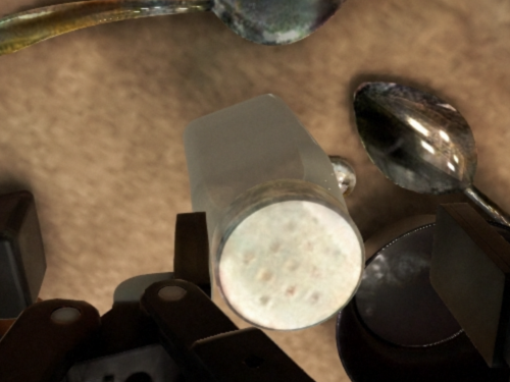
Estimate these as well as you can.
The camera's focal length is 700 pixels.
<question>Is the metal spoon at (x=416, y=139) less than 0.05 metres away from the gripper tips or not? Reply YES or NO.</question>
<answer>NO</answer>
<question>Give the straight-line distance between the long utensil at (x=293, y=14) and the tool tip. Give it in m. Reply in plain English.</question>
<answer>Straight-line range from the fingertips to the long utensil at (x=293, y=14): 0.118 metres.</answer>
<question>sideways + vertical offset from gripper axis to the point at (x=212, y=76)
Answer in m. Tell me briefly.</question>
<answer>Go 0.020 metres to the left and 0.018 metres up.</answer>
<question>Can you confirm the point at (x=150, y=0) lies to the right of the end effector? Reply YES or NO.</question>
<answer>NO</answer>
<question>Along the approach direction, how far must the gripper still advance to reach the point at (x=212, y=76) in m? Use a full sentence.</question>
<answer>Projected onto the approach axis, the distance from the fingertips to the point at (x=212, y=76) comes to 0.115 metres.</answer>
